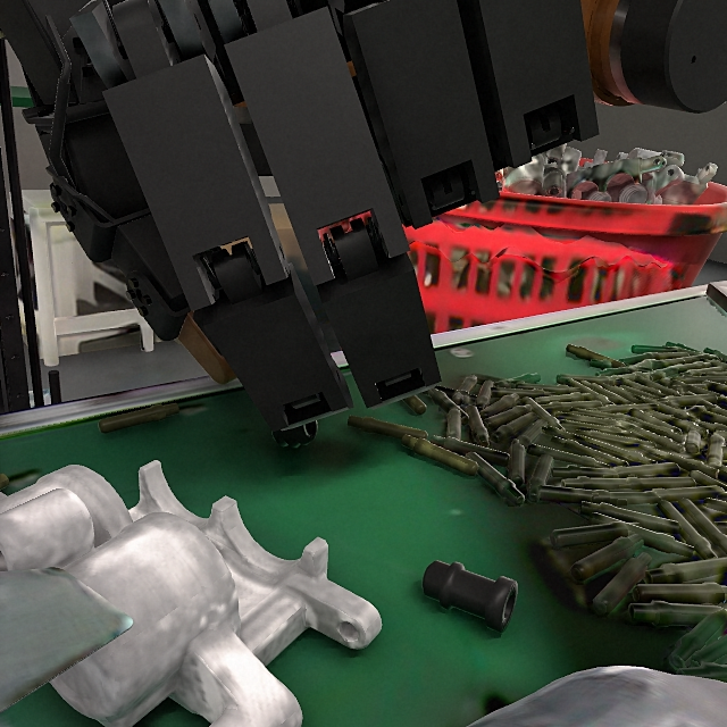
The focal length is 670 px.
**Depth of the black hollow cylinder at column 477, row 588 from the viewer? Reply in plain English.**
Estimated at 17.8 centimeters.

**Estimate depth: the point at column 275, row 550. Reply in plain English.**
20.2 centimeters or so.

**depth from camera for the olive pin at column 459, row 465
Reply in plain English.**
About 25.0 centimeters.

